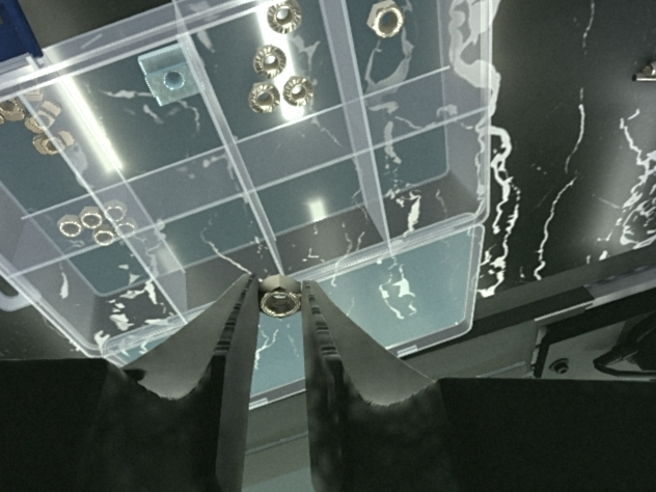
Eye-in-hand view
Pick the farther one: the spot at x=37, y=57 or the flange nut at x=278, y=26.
the flange nut at x=278, y=26
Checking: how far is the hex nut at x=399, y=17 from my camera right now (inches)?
7.8 inches
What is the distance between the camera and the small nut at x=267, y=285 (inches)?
5.7 inches
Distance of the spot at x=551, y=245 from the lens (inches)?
13.4 inches
